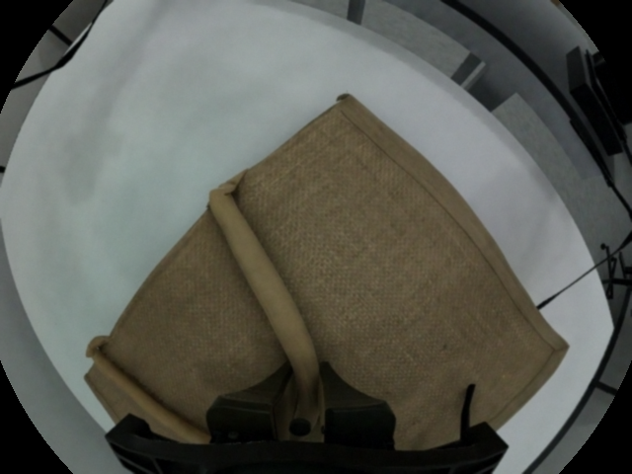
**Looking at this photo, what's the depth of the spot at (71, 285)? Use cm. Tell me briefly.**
About 16.7 cm.

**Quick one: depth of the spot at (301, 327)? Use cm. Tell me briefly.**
Estimated at 10.6 cm.

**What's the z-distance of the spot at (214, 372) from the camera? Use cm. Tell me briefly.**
Estimated at 12.6 cm.

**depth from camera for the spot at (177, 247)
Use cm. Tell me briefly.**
Depth: 11.6 cm.

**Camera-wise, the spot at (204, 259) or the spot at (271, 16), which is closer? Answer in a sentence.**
The spot at (204, 259) is nearer the lens.

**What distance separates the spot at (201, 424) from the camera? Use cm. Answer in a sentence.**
It's about 12.6 cm away.

